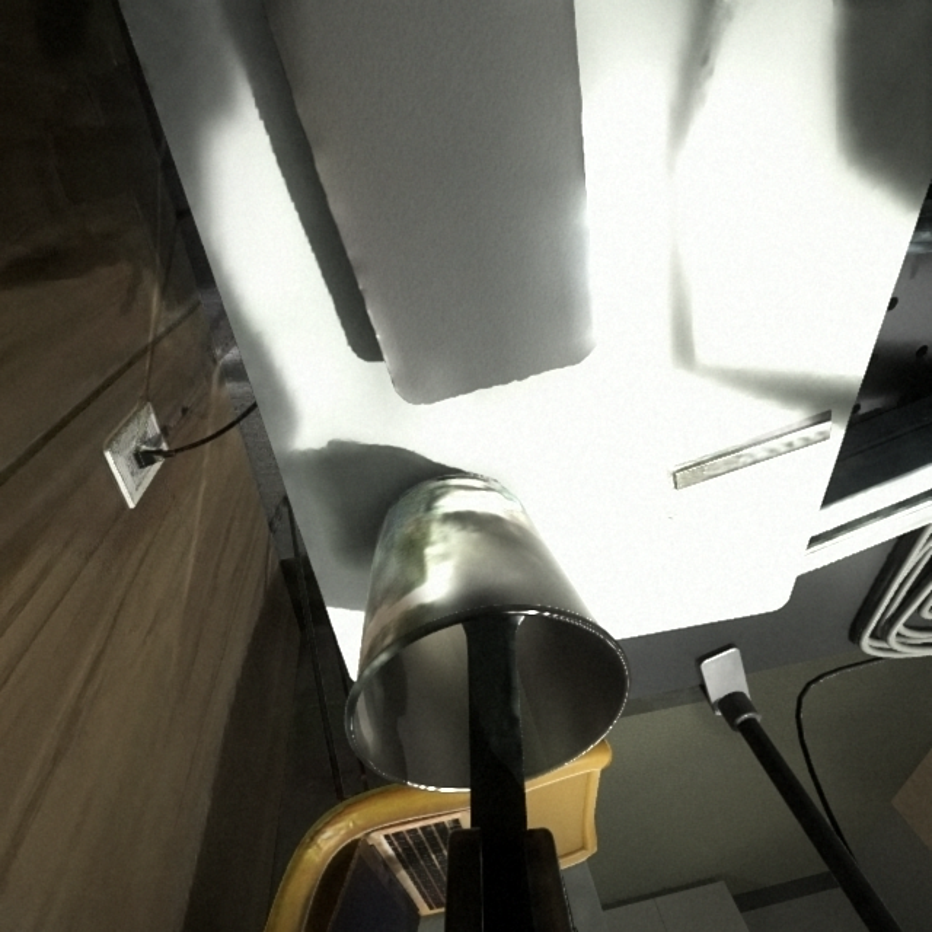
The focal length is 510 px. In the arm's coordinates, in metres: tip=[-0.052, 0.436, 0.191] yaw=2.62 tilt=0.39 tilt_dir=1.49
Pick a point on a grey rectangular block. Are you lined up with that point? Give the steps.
Grey rectangular block: at (487, 92)
Going straight down, the gripper lands at: (443, 567)
Gap right in the picture: about 0.008 m
Gap up in the picture: about 0.142 m
Picture right, in the arm's axes = (cos(yaw), sin(yaw)) = (cos(2.62), sin(2.62)) = (-0.867, 0.498)
Picture up, in the arm's axes = (-sin(yaw), cos(yaw)) = (-0.498, -0.867)
Move = gap right * picture right + gap up * picture up = 0.008 * (-0.867, 0.498) + 0.142 * (-0.498, -0.867) = (-0.078, -0.119) m
Goal = tip + move = (-0.052, 0.436) + (-0.078, -0.119) = (-0.130, 0.317) m
Length of the move = sqrt((-0.078)^2 + (-0.119)^2) = 0.142 m
Lined up (within 0.02 m)? 0.142 >= 0.02, so no
